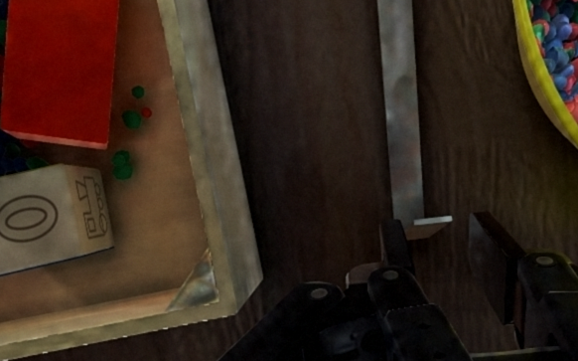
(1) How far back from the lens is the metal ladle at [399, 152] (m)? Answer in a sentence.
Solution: From the lens, the metal ladle at [399, 152] is about 0.190 metres away.
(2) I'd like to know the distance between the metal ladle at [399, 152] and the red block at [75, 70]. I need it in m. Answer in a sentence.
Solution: The distance separating the metal ladle at [399, 152] and the red block at [75, 70] is roughly 0.113 metres.
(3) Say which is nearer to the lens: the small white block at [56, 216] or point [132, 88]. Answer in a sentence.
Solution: Between the small white block at [56, 216] and point [132, 88], the one closer to the camera is the small white block at [56, 216].
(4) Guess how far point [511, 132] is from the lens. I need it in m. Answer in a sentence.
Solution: The z-distance from the camera to point [511, 132] is 0.196 metres.
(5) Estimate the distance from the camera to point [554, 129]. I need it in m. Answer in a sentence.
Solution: Point [554, 129] appears at a camera distance of 0.195 metres.
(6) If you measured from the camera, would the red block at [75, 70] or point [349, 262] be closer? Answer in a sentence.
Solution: Comparing the red block at [75, 70] with point [349, 262], the nearer to the camera is the red block at [75, 70].
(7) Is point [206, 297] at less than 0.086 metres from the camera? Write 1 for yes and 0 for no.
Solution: 0
